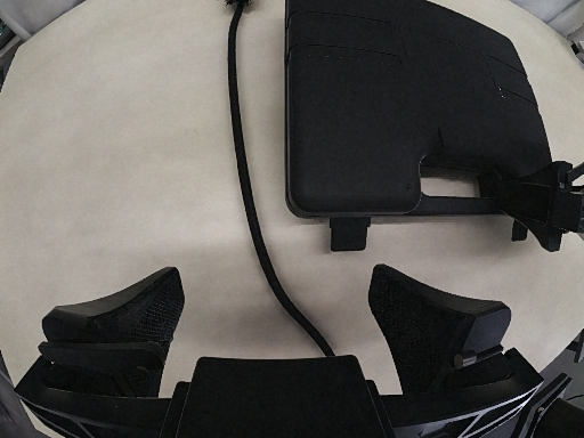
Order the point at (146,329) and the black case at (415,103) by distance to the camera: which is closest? the point at (146,329)
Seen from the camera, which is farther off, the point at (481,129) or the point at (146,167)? the point at (146,167)
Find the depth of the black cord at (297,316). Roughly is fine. 7 inches
